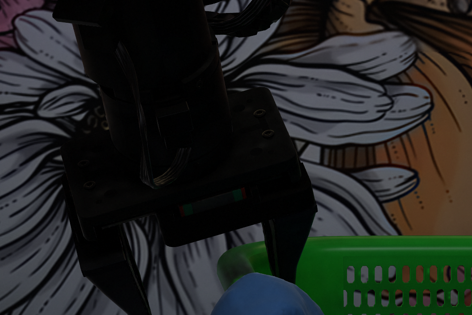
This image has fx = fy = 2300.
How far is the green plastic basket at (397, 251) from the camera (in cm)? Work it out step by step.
Actual span ~ 4.1 cm
Edge pixels: (433, 235), (433, 313)
Span in pixels = 313 - 235 = 78 px
Distance = focal length * actual span / span in pixels = 2300 * 4.1 / 78 = 120.9 cm
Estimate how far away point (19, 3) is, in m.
1.39
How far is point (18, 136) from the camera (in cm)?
139.5
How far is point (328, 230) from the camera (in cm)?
142.1
